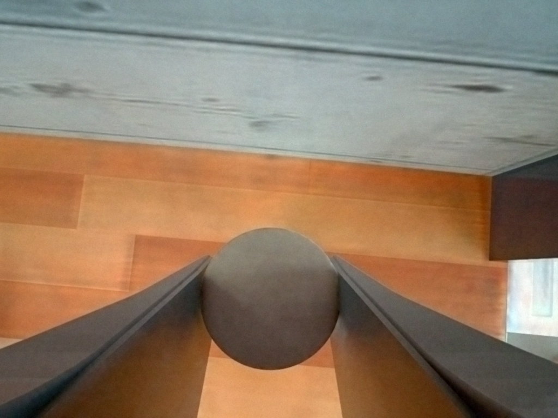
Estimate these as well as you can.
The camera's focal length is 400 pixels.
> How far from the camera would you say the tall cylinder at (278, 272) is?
around 0.084 m
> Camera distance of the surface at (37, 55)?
around 0.118 m
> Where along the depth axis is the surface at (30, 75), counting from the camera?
around 0.135 m
